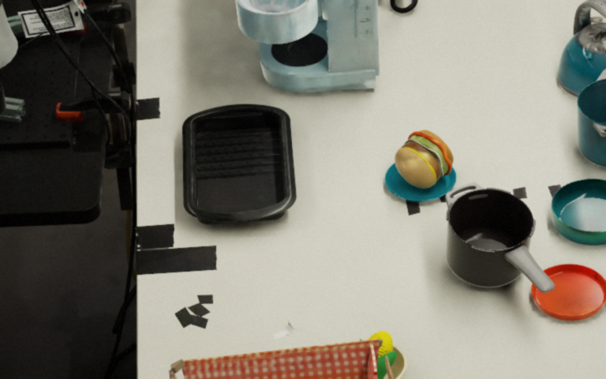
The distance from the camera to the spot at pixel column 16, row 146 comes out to 10.6 feet.
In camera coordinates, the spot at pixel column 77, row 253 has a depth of 14.0 feet.
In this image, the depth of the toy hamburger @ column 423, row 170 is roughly 10.2 feet.
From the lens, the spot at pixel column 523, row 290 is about 9.8 feet away.
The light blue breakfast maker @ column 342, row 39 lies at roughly 10.7 feet from the camera.
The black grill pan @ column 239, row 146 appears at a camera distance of 10.7 feet.
